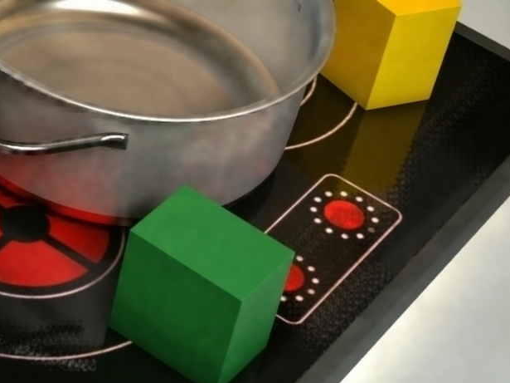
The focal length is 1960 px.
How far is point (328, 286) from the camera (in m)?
0.582
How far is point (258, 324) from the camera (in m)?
0.540
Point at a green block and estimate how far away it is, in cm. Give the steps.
Location: (209, 297)
Edges: (155, 357), (240, 218)
Apparent span = √((240 − 155)² + (357 − 218)²) = 163 px
Actual span ≈ 4.6 cm
Depth = focal length × actual span ÷ apparent span = 1960 × 4.6 ÷ 163 = 55.3 cm
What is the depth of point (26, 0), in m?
0.643
